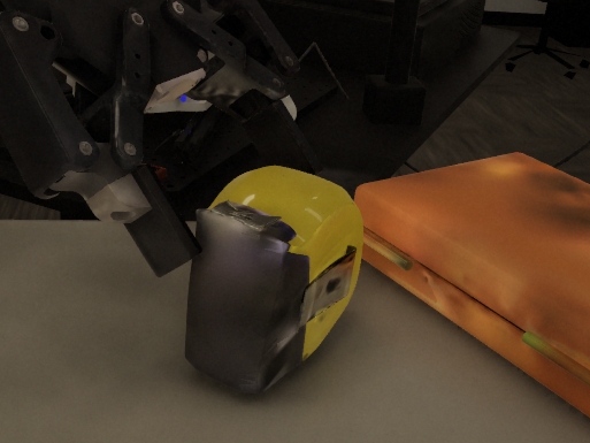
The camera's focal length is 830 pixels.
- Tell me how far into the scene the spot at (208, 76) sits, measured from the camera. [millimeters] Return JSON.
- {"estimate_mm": 361}
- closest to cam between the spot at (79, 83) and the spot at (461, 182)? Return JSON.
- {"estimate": "spot at (79, 83)"}
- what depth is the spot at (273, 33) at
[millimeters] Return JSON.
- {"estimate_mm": 384}
